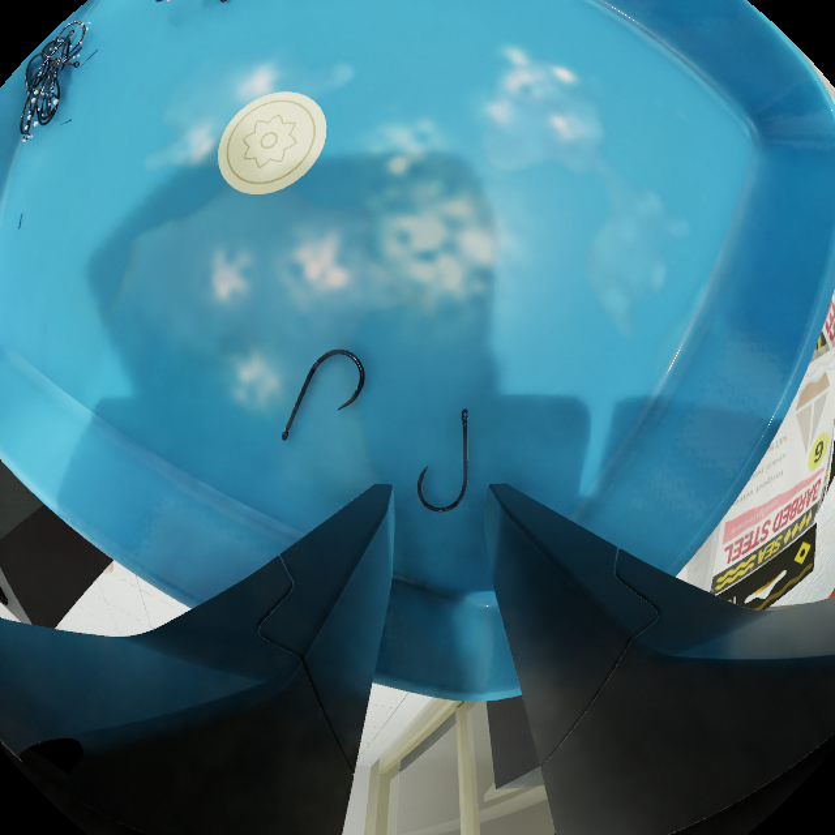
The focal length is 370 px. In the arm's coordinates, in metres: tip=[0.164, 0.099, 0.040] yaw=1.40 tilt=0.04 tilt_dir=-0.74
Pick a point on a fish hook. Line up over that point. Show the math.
Fish hook: at (317, 363)
Where the gripper would land: (438, 480)
Offset right in the picture ~ -0.026 m
Offset up in the picture ~ 0.030 m
Picture right, in the arm's axes = (cos(yaw), sin(yaw)) = (cos(1.40), sin(1.40)) = (0.170, 0.985)
Picture up, in the arm's axes = (-sin(yaw), cos(yaw)) = (-0.985, 0.170)
Move = offset right * picture right + offset up * picture up = -0.026 * (0.170, 0.985) + 0.030 * (-0.985, 0.170) = (-0.034, -0.021) m
Target = tip + move = (0.164, 0.099) + (-0.034, -0.021) = (0.130, 0.078) m
Length of the move = sqrt((-0.034)**2 + (-0.021)**2) = 0.040 m
Lined up before moving (within 0.02 m)? 0.040 >= 0.02, so no
